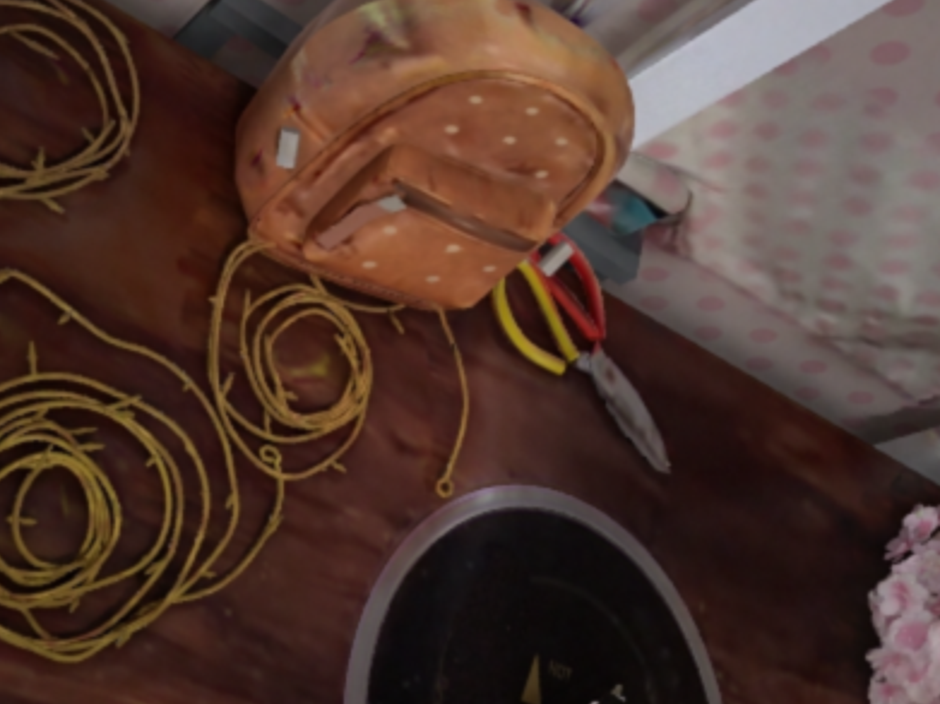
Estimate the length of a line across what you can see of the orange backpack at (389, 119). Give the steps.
Actual size ≈ 19.1 cm
Endpoints: (288, 48), (554, 234)
Size in pixels = √((554 - 288)² + (234 - 48)²) = 325 px
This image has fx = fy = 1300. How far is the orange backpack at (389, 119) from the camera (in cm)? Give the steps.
Depth = focal length · actual size / size in pixels = 1300 · 19.1 / 325 = 76.4 cm
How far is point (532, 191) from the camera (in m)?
0.776
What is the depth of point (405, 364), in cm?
83.4
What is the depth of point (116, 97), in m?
0.761
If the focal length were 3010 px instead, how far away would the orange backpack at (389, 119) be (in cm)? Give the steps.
Depth = focal length · actual size / size in pixels = 3010 · 19.1 / 325 = 176.9 cm
